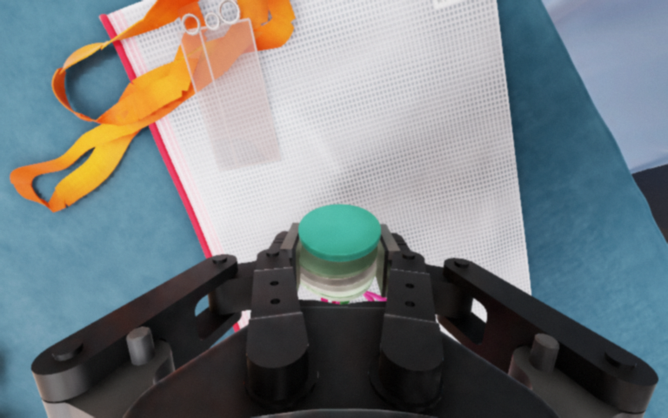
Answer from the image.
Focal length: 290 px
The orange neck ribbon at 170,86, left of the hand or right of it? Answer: left
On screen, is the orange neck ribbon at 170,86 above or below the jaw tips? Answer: above
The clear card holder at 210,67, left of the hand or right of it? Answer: left
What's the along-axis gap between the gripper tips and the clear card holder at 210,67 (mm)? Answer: 63 mm
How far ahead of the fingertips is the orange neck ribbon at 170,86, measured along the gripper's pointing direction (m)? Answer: 0.064 m
